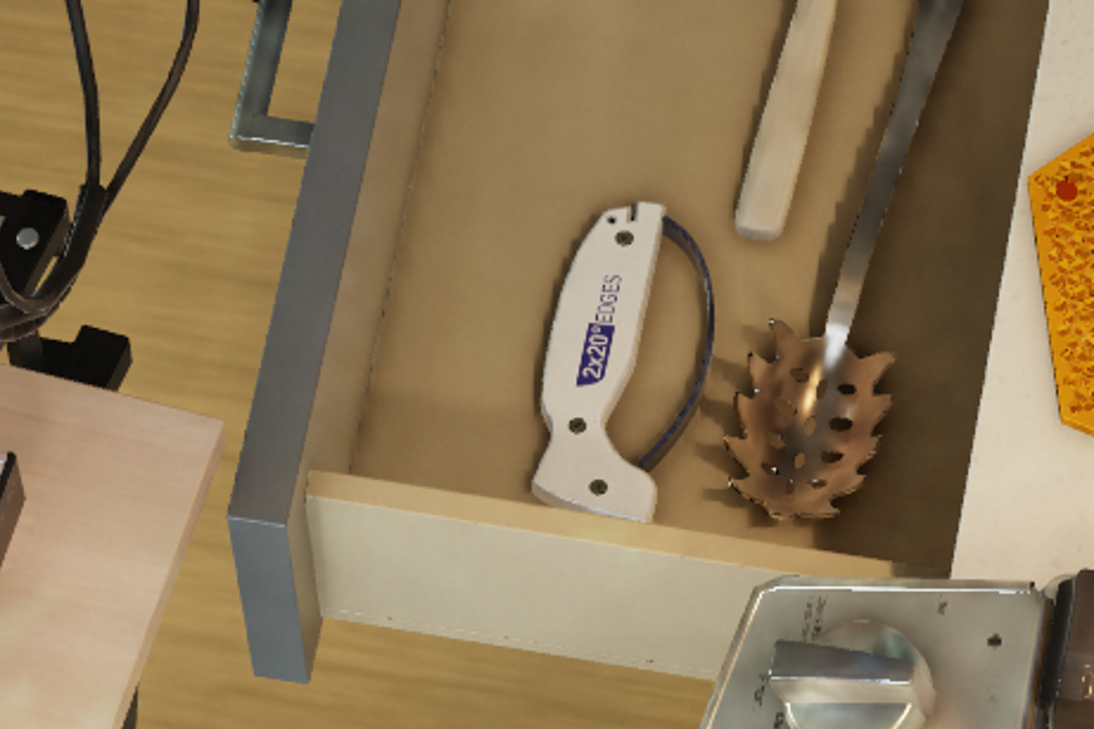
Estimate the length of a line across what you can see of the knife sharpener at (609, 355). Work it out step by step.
Real span ≈ 6.5 cm
Endpoints: (548, 345), (709, 372)
Span in the image = sqrt((709 - 548)^2 + (372 - 345)^2) = 163 px
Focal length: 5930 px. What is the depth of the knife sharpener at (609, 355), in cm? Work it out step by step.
Depth = focal length * real span / span in the image = 5930 * 6.5 / 163 = 236.5 cm
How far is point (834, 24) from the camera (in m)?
2.420
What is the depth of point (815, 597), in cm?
211.6
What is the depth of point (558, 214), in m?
2.393
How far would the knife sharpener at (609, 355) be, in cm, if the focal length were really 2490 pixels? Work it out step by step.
Depth = focal length * real span / span in the image = 2490 * 6.5 / 163 = 99.3 cm
